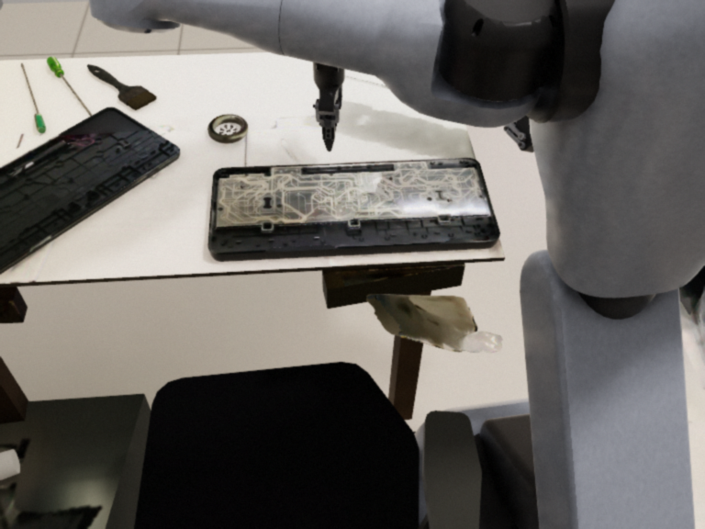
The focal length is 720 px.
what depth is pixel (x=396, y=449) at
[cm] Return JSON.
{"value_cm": 118.4}
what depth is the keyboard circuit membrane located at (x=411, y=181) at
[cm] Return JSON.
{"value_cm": 119.7}
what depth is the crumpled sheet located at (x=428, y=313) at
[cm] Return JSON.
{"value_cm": 111.2}
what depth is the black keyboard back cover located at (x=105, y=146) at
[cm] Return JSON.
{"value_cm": 126.2}
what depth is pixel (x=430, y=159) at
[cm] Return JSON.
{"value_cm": 123.4}
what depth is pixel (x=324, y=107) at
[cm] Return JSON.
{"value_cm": 109.9}
